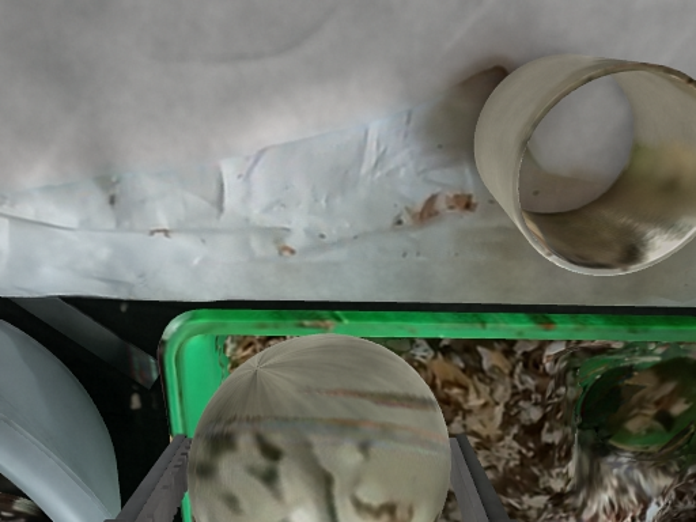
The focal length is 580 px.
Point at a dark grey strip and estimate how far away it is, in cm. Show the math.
Location: (46, 310)
Edges: (34, 297), (157, 377)
Apparent size = sqrt((157 - 34)**2 + (377 - 297)**2) = 147 px
Actual size ~ 9.7 cm
Depth = focal length * actual size / apparent size = 580 * 9.7 / 147 = 38.3 cm
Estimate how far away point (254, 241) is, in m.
0.368
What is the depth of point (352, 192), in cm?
35.6
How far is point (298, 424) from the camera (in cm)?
16.4
